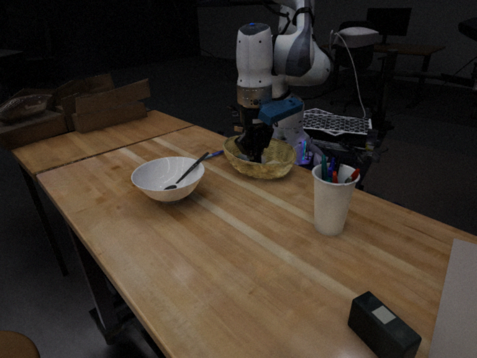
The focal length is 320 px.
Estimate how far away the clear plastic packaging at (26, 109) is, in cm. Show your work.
Physical size: about 7.8 cm
Edge pixels: (23, 96), (28, 118)
Apparent size = sqrt((28 - 23)^2 + (118 - 96)^2) = 23 px
Distance from the camera = focal length * physical size / apparent size = 320 * 7.8 / 23 = 108.5 cm
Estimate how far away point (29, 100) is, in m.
1.167
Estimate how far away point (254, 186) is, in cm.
86.1
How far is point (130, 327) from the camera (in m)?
1.555
